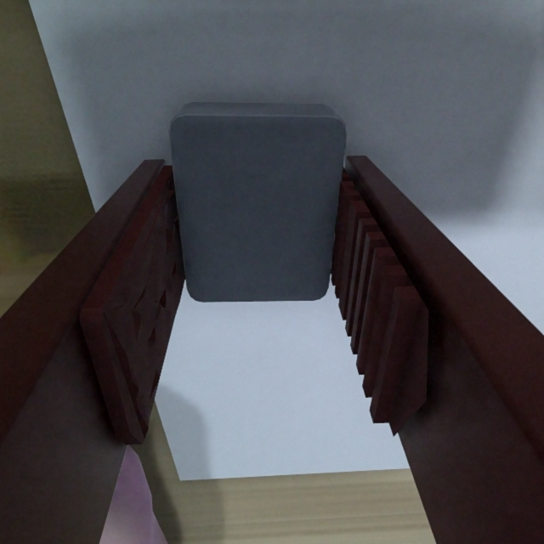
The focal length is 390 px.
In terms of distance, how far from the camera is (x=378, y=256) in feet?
0.149

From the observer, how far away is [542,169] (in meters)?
0.097

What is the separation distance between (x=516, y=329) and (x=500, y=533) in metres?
0.015

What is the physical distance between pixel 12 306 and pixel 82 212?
0.074 m

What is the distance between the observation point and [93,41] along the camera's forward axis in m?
0.078

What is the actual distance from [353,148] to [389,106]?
1.2 centimetres

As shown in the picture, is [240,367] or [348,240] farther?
[240,367]

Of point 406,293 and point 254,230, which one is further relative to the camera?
point 254,230

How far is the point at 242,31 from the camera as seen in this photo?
7.8 centimetres

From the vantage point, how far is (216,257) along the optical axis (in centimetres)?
7.2

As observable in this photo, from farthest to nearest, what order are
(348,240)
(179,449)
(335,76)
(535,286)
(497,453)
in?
(179,449)
(535,286)
(335,76)
(348,240)
(497,453)

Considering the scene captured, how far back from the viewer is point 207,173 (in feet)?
0.208

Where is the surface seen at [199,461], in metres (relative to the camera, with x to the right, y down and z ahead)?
(-0.031, 0.080, 0.165)

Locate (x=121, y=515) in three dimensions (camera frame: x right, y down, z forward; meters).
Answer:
(-0.043, 0.070, 0.112)

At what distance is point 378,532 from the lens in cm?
22.0

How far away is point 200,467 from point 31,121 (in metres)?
0.143

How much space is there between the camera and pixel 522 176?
0.098 meters
